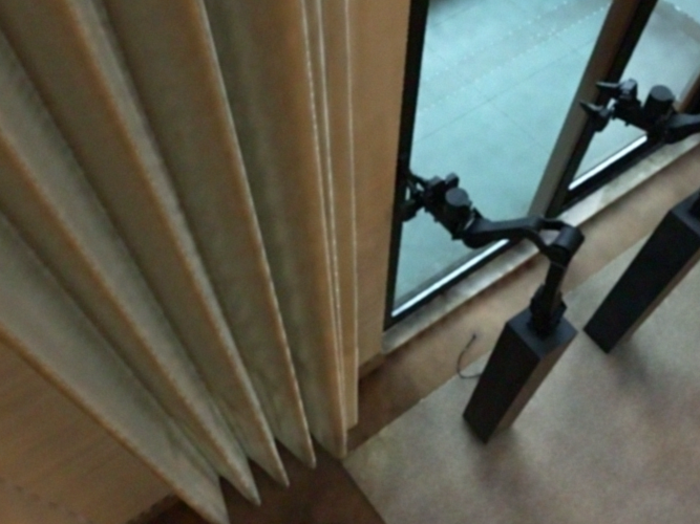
Is it more than 8.5 ft from the camera to the surface at column 499, row 349? (yes/no)
No.
Work out how far the surface at column 499, row 349 is from the surface at column 596, row 443.
Around 2.8 ft.
From where this photo was taken, how far away is the surface at column 596, row 443?
Around 8.0 ft.
Estimate the true distance between the surface at column 228, row 392 and the surface at column 246, row 422.
Around 0.7 ft.
Less than 14 ft from the camera: is that where the surface at column 246, row 422 is? (yes/no)
Yes.
Compared to the surface at column 33, row 439, how much farther from the lens is the surface at column 106, row 489?
Around 1.5 ft.
